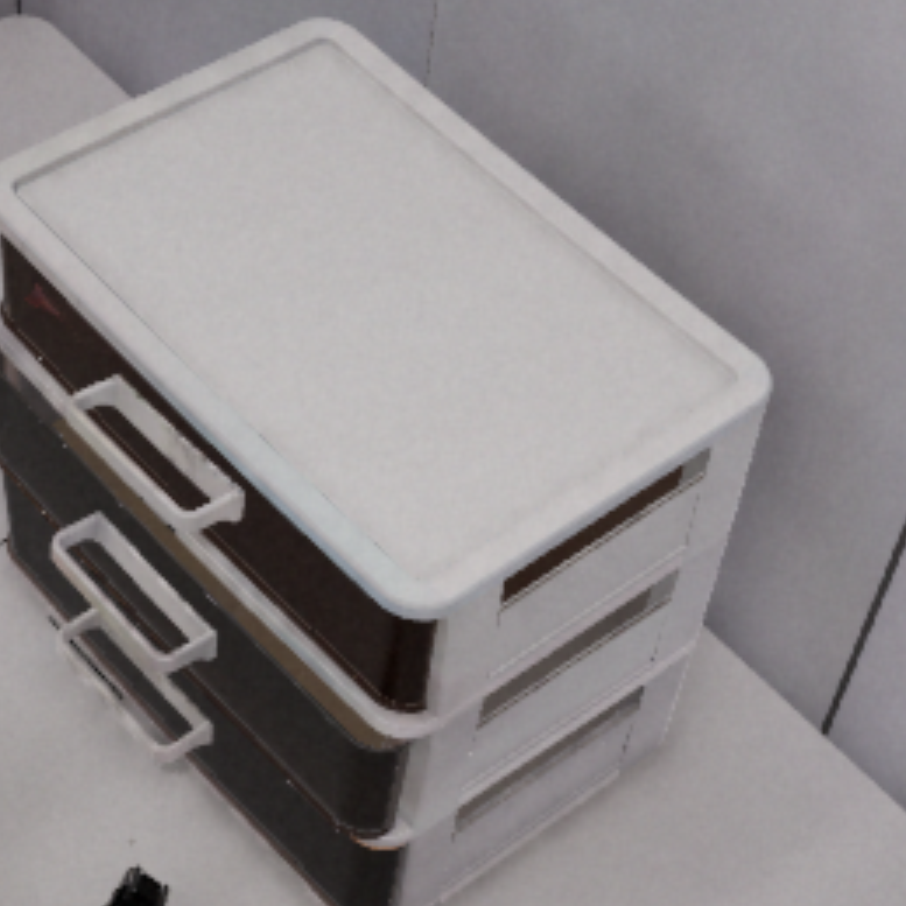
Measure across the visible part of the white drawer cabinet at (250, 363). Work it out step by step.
Real size ≈ 46.6 cm
Edges: (24, 150), (657, 746)
Size in the image = sqrt((657 - 24)^2 + (746 - 150)^2) = 869 px
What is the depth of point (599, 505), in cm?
104.6
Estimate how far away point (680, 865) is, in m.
1.276
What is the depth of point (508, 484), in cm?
105.6
